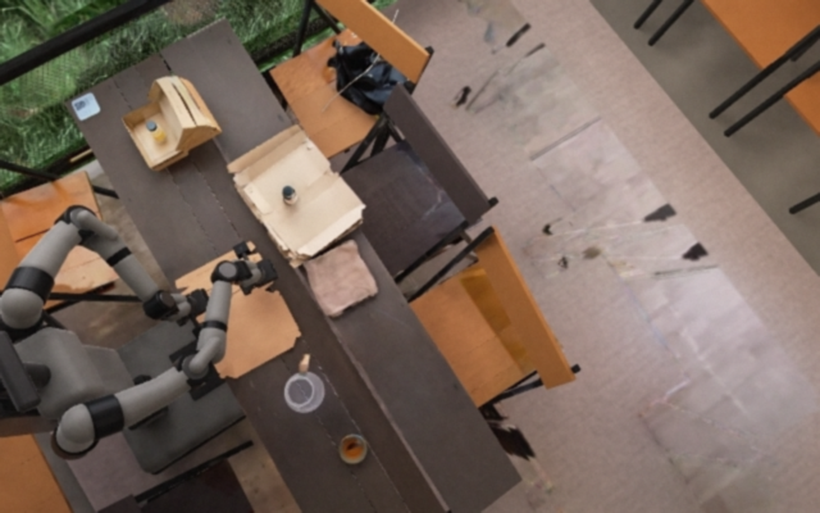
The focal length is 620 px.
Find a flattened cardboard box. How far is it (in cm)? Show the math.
Position in the image: (237, 166)
Edge pixels: (237, 171), (291, 125)
Apparent size = √((291 - 237)² + (171 - 125)²) = 71 px
Actual size ≈ 22.7 cm
Distance = focal length × actual size / apparent size = 620 × 22.7 / 71 = 198.2 cm
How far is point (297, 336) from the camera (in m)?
1.902
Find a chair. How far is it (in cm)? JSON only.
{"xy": [479, 321], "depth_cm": 218.7}
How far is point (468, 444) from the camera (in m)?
1.861
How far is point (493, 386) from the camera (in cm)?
214.1
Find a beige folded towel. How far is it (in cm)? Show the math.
Position in the image: (340, 291)
Edge pixels: (326, 252), (353, 306)
Apparent size = √((353 - 326)² + (306 - 252)²) = 60 px
Actual size ≈ 18.9 cm
Distance = focal length × actual size / apparent size = 620 × 18.9 / 60 = 195.3 cm
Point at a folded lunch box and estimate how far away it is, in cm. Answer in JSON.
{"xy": [174, 123], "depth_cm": 195.1}
